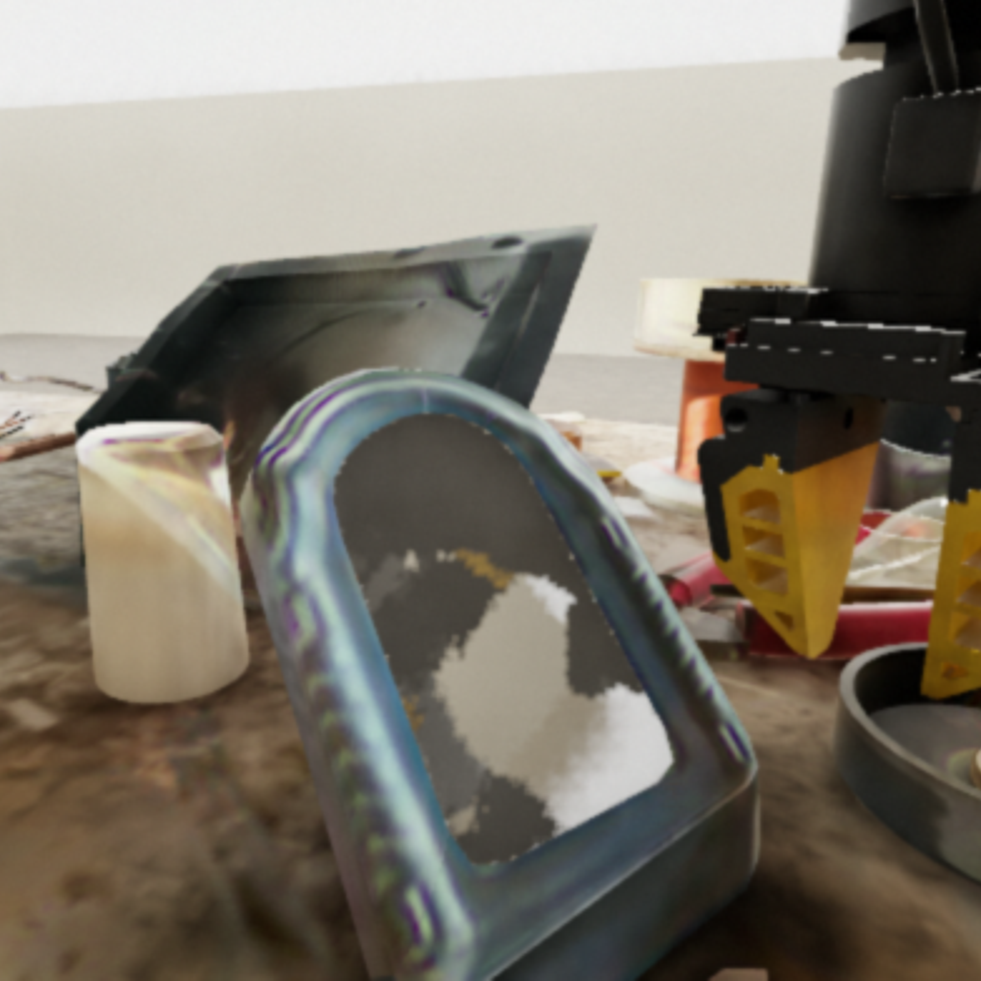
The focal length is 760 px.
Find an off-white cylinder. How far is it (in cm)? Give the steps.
Pixel: (156, 563)
Edges: (151, 421), (174, 702)
Span in the image = √((174 − 151)² + (702 − 421)²) = 282 px
Physical span ≈ 7.8 cm
Depth = focal length × physical span ÷ span in the image = 760 × 7.8 ÷ 282 = 21.0 cm
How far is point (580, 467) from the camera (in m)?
0.18
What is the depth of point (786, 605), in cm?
20.7
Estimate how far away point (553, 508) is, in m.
0.17
